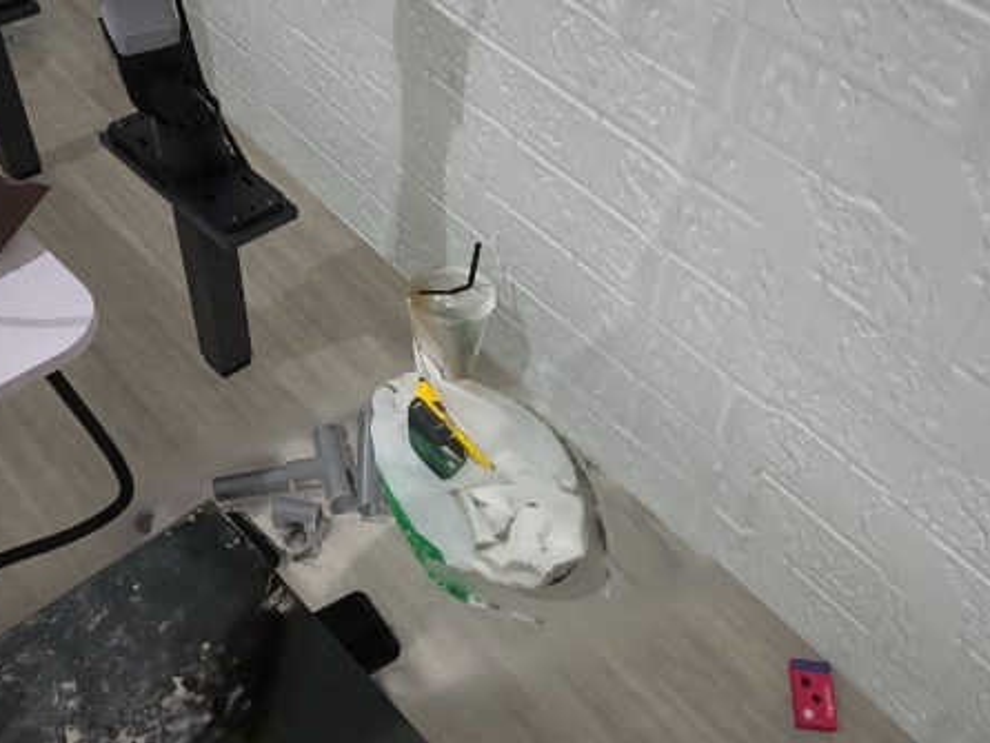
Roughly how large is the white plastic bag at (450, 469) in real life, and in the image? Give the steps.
Real size ≈ 23.7 cm
Edge pixels: (373, 440), (585, 519)
Size in the image = √((585 - 373)² + (519 - 440)²) = 226 px
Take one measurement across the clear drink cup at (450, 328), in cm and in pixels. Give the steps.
Real size ≈ 12.8 cm
Edge pixels: (450, 266), (450, 380)
Size in the image = 380 - 266 = 114 px
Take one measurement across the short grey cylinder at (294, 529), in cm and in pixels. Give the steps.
Real size ≈ 6.1 cm
Edge pixels: (290, 558), (299, 499)
Size in the image = √((299 - 290)² + (558 - 499)²) = 60 px
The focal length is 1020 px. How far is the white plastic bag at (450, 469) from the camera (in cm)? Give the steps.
Depth = focal length · real size / size in the image = 1020 · 23.7 / 226 = 107.0 cm
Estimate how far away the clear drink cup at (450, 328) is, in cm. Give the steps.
Depth = focal length · real size / size in the image = 1020 · 12.8 / 114 = 114.5 cm
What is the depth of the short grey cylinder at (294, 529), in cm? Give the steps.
Depth = focal length · real size / size in the image = 1020 · 6.1 / 60 = 103.7 cm
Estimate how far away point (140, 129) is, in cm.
99.2
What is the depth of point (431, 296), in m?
1.087
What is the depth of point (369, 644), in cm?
96.3
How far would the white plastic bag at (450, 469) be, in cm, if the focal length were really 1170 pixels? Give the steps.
Depth = focal length · real size / size in the image = 1170 · 23.7 / 226 = 122.7 cm
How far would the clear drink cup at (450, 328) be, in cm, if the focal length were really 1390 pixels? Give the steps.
Depth = focal length · real size / size in the image = 1390 · 12.8 / 114 = 156.1 cm
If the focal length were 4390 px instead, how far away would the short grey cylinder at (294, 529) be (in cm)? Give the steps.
Depth = focal length · real size / size in the image = 4390 · 6.1 / 60 = 446.3 cm
